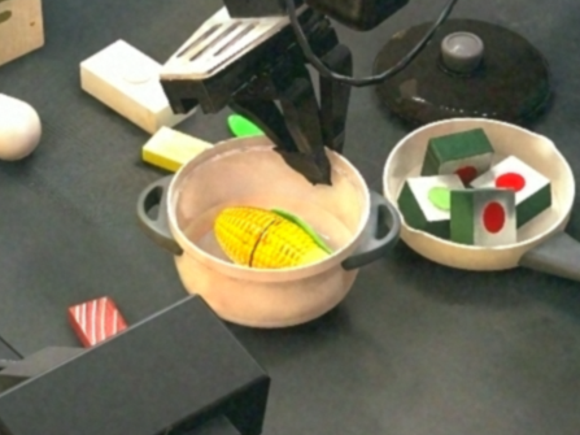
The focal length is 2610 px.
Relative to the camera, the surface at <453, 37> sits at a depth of 1.68 m.
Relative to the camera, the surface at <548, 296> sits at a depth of 1.55 m.
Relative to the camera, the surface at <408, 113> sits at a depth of 1.66 m.
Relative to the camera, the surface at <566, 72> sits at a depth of 1.71 m.
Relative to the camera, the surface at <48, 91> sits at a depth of 1.69 m.
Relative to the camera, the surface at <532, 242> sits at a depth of 1.54 m.
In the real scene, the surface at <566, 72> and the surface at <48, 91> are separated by 0.34 m, point to point.
